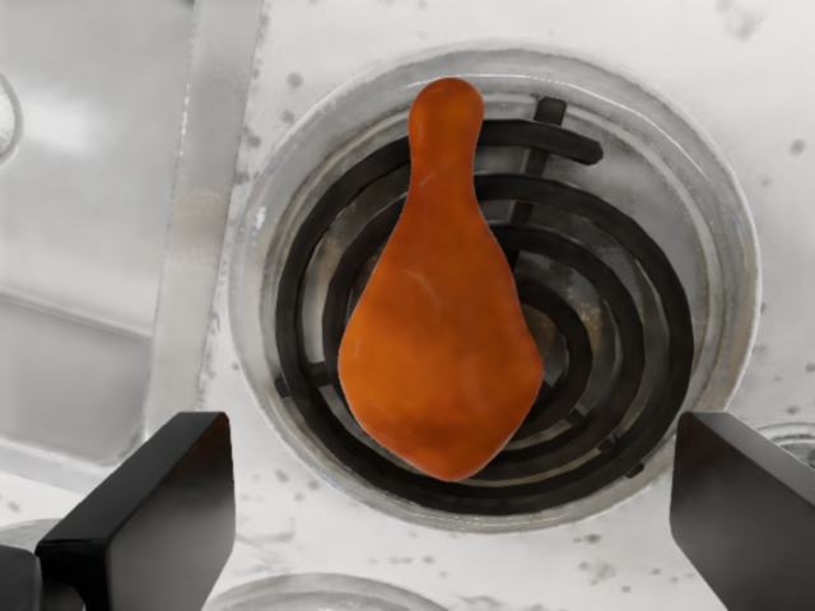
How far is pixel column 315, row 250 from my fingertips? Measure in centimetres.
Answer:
5.7 centimetres
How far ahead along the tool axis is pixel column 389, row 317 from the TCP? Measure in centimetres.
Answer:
1.6 centimetres
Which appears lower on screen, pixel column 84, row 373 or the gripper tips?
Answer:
the gripper tips
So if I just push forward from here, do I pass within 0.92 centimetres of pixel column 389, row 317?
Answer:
nope
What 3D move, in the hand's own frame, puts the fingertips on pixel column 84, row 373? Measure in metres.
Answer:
0.127 metres left; 0.025 metres down; 0.110 metres forward
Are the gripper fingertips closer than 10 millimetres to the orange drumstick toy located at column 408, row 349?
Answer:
nope
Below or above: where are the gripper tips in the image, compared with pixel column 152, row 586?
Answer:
above
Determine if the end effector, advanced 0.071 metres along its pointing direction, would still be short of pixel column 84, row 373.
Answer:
yep
